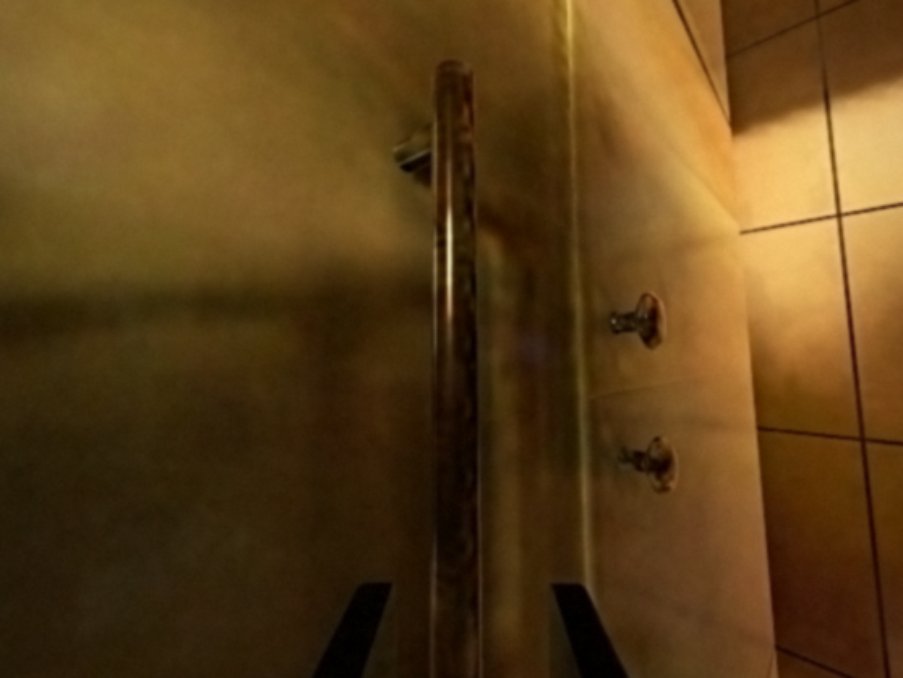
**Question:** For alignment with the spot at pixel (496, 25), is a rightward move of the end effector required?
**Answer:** yes

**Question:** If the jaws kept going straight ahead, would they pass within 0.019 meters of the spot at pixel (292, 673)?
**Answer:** no

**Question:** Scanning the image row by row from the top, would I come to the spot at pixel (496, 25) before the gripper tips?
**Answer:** yes

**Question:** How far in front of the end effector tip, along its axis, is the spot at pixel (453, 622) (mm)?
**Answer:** about 13 millimeters

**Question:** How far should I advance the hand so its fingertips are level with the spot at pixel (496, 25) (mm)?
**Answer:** about 69 millimeters

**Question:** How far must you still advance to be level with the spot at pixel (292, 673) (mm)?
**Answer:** about 11 millimeters

